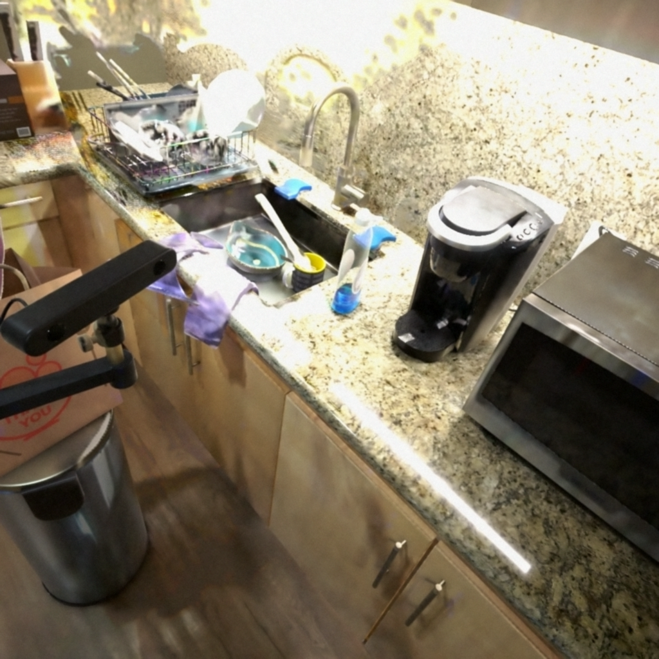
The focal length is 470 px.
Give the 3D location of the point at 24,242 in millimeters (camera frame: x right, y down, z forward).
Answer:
(-929, -263, 1423)

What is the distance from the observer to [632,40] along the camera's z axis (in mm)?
563

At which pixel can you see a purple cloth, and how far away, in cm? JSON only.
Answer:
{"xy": [185, 243], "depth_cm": 112.5}

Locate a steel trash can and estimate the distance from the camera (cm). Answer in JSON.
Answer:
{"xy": [73, 511], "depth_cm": 95.9}

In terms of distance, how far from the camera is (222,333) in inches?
39.61

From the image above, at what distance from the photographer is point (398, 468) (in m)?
0.77

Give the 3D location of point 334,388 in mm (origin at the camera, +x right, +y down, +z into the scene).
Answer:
(10, 111, 879)

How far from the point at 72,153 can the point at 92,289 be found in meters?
1.22

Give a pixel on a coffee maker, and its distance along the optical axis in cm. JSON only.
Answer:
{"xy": [457, 248], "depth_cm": 79.6}

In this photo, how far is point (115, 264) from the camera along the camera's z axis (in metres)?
0.46

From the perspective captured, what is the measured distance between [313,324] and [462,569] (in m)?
0.53

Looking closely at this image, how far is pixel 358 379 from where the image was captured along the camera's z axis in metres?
0.90

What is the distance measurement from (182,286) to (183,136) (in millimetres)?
440

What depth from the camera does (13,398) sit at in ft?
1.49

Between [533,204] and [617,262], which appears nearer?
[617,262]

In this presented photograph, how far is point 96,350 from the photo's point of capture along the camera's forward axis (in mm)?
894

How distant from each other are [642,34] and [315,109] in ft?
2.25

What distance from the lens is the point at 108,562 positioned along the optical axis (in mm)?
1200

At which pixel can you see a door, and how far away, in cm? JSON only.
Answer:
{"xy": [331, 522], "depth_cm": 108.1}

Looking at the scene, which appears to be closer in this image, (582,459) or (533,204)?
(582,459)

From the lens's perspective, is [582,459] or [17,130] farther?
[17,130]
